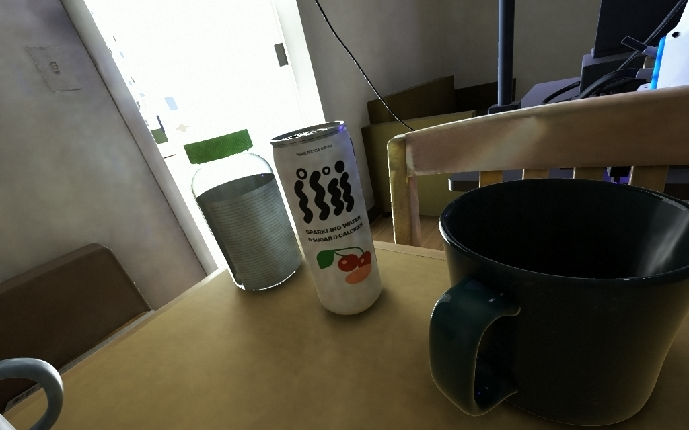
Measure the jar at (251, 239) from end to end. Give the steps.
True span ≈ 13.4 cm
Edges: (224, 157), (268, 287)
Span in the image = √((268 - 224)² + (287 - 157)²) = 137 px
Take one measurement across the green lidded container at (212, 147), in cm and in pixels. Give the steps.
True span ≈ 5.7 cm
Edges: (187, 155), (250, 137)
Span in the image = √((250 - 187)² + (155 - 137)²) = 66 px
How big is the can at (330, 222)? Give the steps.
True span ≈ 14.7 cm
Edges: (306, 127), (353, 314)
Span in the image = √((353 - 306)² + (314 - 127)²) = 193 px
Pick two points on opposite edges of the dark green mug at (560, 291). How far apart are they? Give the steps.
True span ≈ 13.1 cm
Edges: (549, 419), (571, 178)
Span in the image = √((571 - 549)² + (419 - 178)²) = 242 px
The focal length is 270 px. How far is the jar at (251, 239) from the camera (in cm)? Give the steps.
Depth = focal length · true span / span in the image = 270 · 13.4 / 137 = 26.4 cm
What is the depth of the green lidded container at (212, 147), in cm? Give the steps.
Depth = focal length · true span / span in the image = 270 · 5.7 / 66 = 23.3 cm
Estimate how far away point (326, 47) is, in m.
1.55
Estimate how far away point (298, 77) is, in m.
1.54
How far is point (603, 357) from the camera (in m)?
0.11
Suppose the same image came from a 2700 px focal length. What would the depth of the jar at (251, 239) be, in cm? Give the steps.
Depth = focal length · true span / span in the image = 2700 · 13.4 / 137 = 264.1 cm
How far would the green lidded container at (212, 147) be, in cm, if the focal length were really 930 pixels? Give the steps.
Depth = focal length · true span / span in the image = 930 · 5.7 / 66 = 80.3 cm
